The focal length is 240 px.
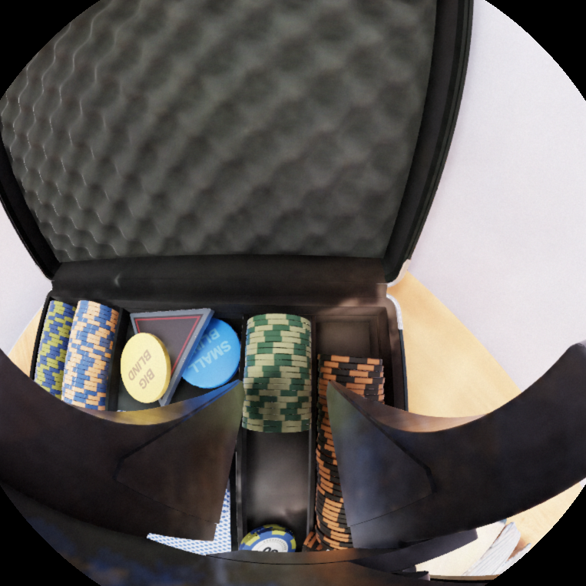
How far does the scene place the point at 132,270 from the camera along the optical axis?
0.484 ft

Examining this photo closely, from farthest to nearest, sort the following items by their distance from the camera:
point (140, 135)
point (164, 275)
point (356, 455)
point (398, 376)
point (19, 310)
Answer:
point (19, 310) > point (164, 275) > point (398, 376) > point (140, 135) > point (356, 455)

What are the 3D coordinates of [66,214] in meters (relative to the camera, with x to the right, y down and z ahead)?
(-0.169, -0.059, 0.117)

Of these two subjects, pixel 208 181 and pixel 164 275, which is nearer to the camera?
pixel 208 181

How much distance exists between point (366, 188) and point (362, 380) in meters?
0.10

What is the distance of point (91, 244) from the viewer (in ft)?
0.46

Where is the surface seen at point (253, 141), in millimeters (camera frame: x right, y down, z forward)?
(-20, -74, 102)

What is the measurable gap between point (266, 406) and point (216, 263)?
3.72 inches

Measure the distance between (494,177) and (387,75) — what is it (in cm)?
8.2

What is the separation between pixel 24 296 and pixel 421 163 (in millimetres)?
465

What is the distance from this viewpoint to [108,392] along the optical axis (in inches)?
5.00

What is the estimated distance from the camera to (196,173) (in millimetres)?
109

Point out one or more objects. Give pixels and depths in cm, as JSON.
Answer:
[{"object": "black triangle", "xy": [182, 344], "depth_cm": 14.1}, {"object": "yellow round button", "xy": [145, 365], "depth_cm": 13.6}]

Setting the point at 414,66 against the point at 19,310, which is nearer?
the point at 414,66

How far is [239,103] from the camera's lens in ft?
0.28

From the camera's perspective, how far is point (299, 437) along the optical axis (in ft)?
0.45

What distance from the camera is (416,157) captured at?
0.10 m

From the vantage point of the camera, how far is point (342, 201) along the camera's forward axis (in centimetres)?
12.2
